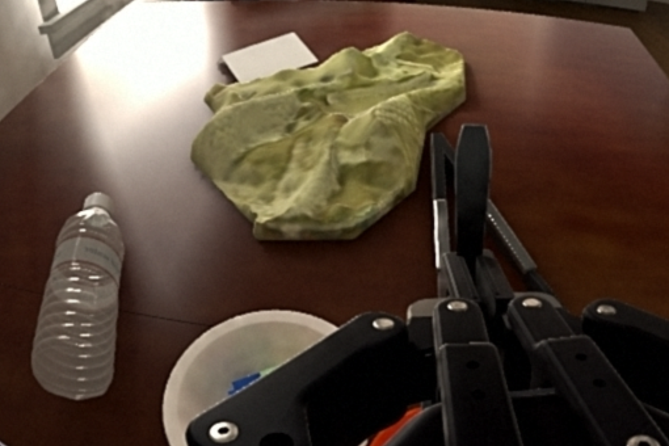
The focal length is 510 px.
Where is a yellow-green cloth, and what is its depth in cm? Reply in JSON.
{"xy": [366, 134], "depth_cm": 49.5}
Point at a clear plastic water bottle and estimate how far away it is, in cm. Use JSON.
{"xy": [64, 314], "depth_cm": 29.4}
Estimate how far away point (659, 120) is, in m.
0.621
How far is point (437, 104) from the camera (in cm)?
61.1
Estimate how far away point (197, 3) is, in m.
0.946
